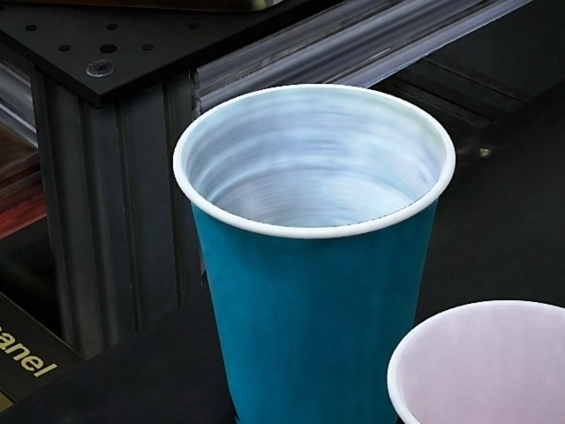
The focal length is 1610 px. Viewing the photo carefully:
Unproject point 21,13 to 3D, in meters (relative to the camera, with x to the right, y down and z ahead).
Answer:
(-0.117, -0.089, 0.722)

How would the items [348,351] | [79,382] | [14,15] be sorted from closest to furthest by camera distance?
[348,351] < [79,382] < [14,15]

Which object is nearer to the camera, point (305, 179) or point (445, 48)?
point (305, 179)

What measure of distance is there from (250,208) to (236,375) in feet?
0.209

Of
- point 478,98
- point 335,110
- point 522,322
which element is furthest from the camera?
point 478,98

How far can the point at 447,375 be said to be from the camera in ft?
1.692

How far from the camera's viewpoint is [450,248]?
2.321 ft

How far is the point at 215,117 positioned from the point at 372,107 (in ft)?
0.189

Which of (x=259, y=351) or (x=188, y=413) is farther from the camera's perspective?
(x=188, y=413)

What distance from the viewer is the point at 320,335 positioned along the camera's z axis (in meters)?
0.549

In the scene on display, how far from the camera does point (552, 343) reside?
513 millimetres

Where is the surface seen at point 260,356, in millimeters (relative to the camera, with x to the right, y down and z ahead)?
(-8, 50, 564)

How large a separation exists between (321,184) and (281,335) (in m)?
0.078

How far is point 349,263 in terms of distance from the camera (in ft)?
1.736

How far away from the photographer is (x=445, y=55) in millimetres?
1738

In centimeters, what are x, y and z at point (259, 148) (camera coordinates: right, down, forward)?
(-0.8, -2.3, 59.5)

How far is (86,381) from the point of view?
0.638 metres

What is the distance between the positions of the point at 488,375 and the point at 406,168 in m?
0.096

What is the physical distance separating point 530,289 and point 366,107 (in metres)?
0.138

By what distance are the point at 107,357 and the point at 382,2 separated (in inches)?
8.76

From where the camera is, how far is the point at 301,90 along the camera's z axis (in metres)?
0.591

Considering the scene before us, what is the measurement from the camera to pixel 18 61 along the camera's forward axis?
2.332ft
